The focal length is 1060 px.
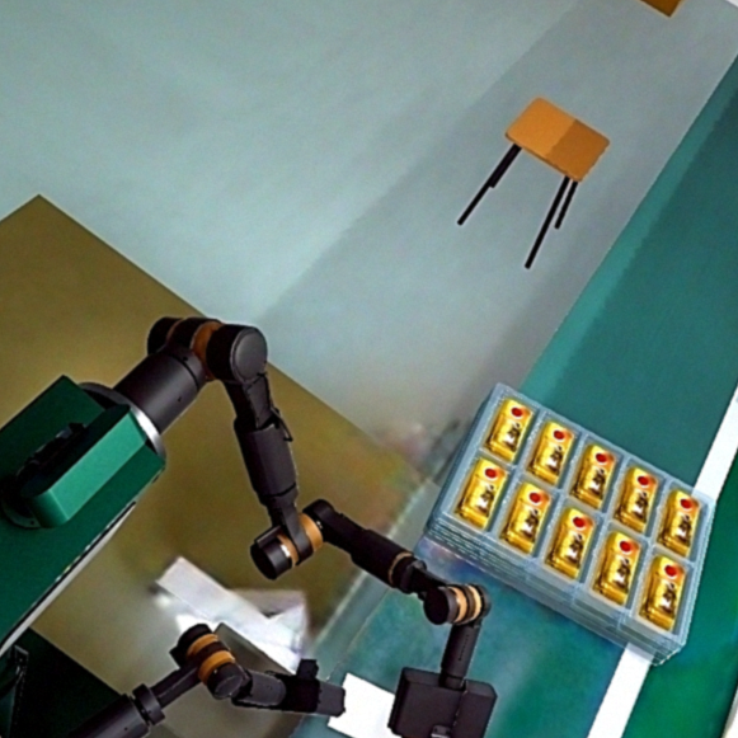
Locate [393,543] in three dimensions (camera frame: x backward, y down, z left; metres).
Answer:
(-1.621, 0.266, -0.037)

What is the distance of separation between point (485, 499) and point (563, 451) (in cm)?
22.6

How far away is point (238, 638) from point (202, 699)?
0.132 metres

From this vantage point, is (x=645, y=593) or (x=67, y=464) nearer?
(x=67, y=464)

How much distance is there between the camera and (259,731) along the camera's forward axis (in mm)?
1852

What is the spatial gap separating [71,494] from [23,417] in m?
0.247

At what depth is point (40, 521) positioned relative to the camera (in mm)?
1065

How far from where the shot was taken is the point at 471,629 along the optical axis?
154.2 cm

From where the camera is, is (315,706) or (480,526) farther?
(480,526)

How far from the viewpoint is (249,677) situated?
4.717 feet

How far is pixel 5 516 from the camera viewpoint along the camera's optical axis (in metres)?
1.204

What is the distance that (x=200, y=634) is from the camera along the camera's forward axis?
1438 mm

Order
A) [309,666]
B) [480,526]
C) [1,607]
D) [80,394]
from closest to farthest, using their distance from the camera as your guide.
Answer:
[1,607], [80,394], [309,666], [480,526]

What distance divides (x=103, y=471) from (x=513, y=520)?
3.344ft

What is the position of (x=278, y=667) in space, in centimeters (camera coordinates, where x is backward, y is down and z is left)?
(-193.4, 54.4, 16.4)

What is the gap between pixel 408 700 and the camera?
1546 mm

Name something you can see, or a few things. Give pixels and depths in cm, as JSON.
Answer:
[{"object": "yellow electronic gadget", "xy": [654, 598], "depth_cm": 193.6}, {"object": "tray", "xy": [617, 625], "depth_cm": 191.0}]

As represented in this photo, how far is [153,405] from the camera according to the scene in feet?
4.676
